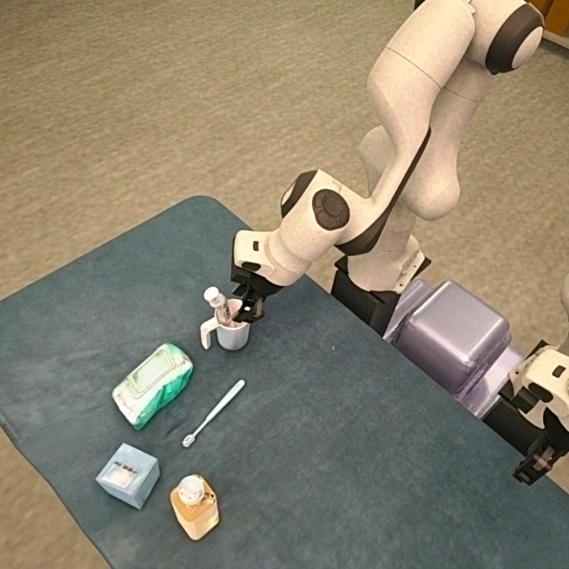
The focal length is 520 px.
**Question:** Need depth of the light blue cup at (x=237, y=339) from the camera.
a: 116.3 cm b: 56.4 cm
**Answer:** a

**Question:** Need depth of the light blue toothbrush at (x=239, y=385) from the camera.
a: 164.9 cm b: 114.4 cm c: 237.8 cm
**Answer:** b

**Question:** Need depth of the small blue box at (x=133, y=477) from the camera.
a: 93.6 cm b: 50.4 cm
**Answer:** a

**Question:** Need depth of the surface at (x=266, y=374) from the camera.
a: 117.4 cm b: 500.8 cm c: 1034.4 cm d: 242.4 cm
**Answer:** a

**Question:** Need depth of the surface at (x=128, y=231) from the camera.
a: 140.0 cm b: 294.4 cm
**Answer:** a

